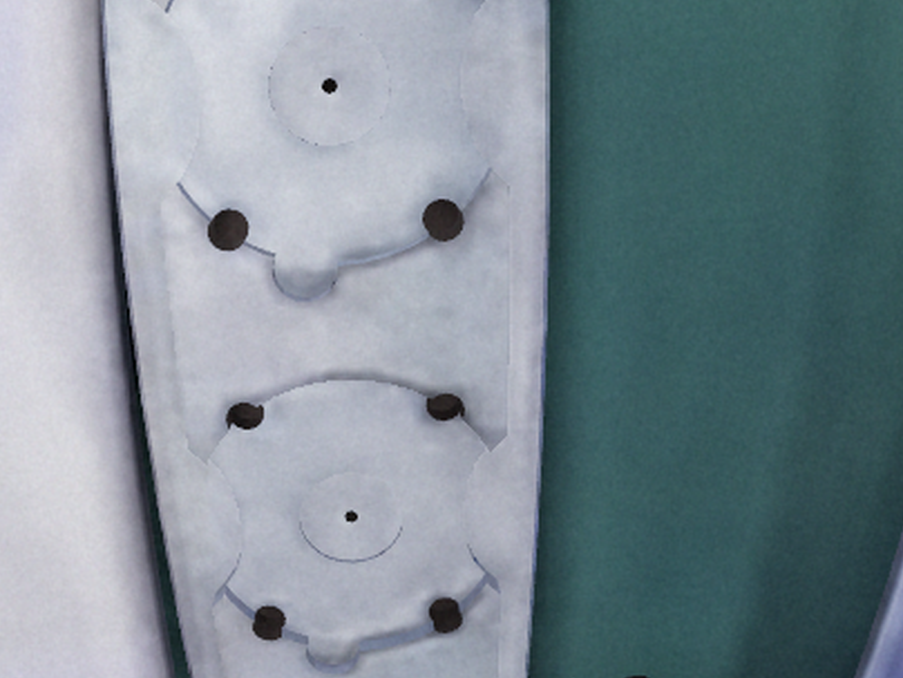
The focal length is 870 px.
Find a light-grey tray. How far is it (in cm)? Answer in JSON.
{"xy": [347, 191], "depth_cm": 8.9}
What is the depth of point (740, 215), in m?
0.102
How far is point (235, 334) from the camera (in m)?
0.092
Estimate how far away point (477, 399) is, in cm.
9.6
